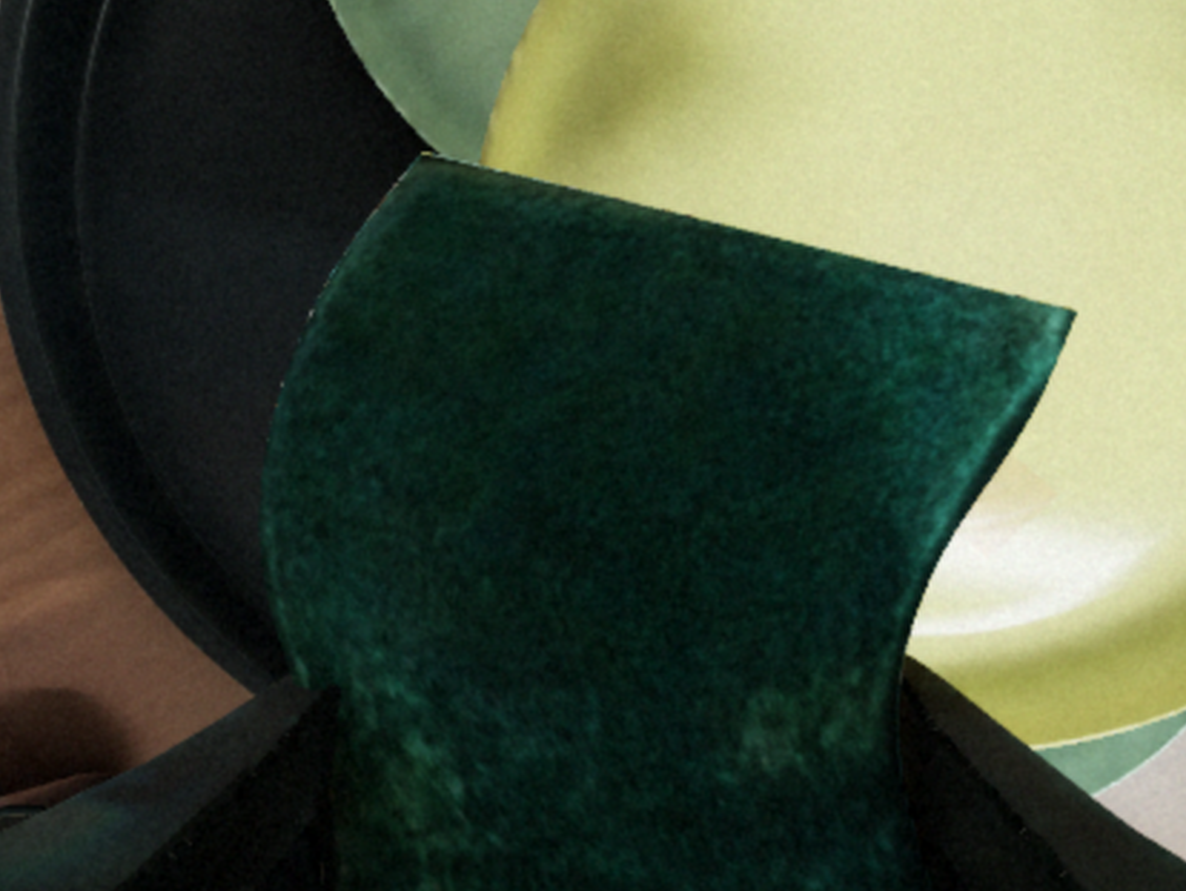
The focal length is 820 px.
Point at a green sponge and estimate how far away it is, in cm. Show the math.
Position in the image: (560, 720)
Endpoints: (272, 613), (899, 717)
Apparent size = sqrt((899 - 272)^2 + (717 - 613)^2) = 636 px
True size ≈ 5.7 cm
Depth = focal length * true size / apparent size = 820 * 5.7 / 636 = 7.3 cm
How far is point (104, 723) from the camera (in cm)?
29.7
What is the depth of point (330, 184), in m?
0.245
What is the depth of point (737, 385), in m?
0.074
